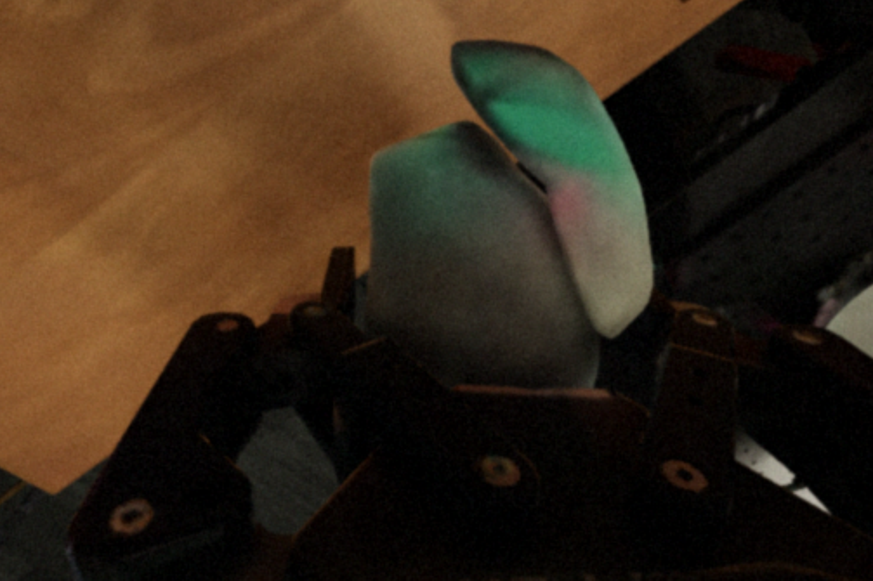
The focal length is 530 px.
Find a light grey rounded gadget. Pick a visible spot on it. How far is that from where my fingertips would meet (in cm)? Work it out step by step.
Where the fingertips would meet: pixel (467, 266), depth ≈ 17.3 cm
Light grey rounded gadget: pixel (460, 287), depth ≈ 11.5 cm
Forward = object depth - fingertip depth = 11.5 - 17.3 = -5.8 cm
Right of the fingertips ≈ -1.2 cm
Down from the fingertips ≈ 0.1 cm
Distance = √(forward² + right² + down²) = √((-5.8)² + (-1.2)² + 0.1²) = 5.9 cm
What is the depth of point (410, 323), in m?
0.119
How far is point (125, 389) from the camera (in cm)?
37.5
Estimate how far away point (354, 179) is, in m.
0.331
